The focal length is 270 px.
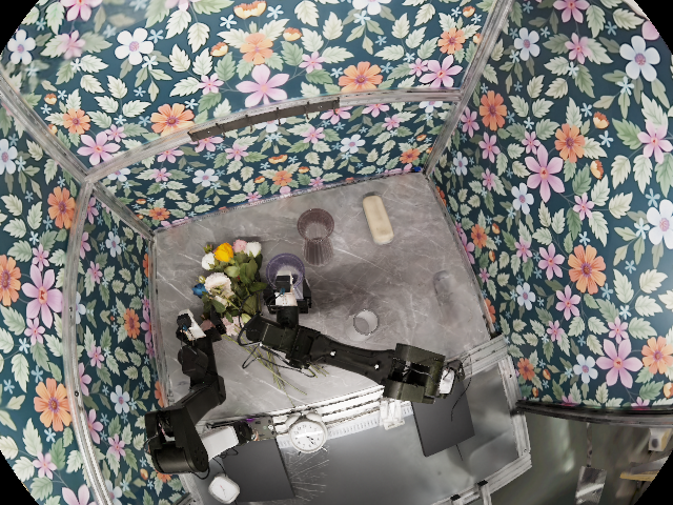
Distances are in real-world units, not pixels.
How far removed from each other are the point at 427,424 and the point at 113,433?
3.026ft

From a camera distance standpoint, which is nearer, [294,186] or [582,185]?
[582,185]

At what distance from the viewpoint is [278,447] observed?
65.2 cm

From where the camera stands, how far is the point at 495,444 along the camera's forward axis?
0.663 meters

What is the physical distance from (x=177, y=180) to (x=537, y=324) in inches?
48.08

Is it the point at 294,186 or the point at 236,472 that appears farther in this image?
the point at 294,186

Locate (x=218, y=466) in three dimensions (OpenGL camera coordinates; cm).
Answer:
(-38.7, -70.0, -62.3)

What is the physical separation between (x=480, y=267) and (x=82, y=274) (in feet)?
4.303

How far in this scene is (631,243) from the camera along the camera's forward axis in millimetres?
300

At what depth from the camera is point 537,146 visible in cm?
50.4

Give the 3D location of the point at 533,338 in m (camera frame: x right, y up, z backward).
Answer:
(0.617, -0.268, -0.655)

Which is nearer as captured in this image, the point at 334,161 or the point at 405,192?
the point at 334,161

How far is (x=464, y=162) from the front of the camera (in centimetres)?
83.8

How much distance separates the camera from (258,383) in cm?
73.8

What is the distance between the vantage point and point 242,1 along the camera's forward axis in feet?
1.085

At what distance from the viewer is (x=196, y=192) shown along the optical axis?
0.835 meters

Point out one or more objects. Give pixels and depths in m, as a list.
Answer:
- ribbed glass vase (315, 245): 0.745 m
- white alarm clock (311, 439): 0.628 m
- beige rounded block (379, 231): 0.883 m
- white rose (220, 289): 0.768 m
- clear glass vessel (360, 326): 0.807 m

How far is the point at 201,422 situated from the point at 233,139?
888mm
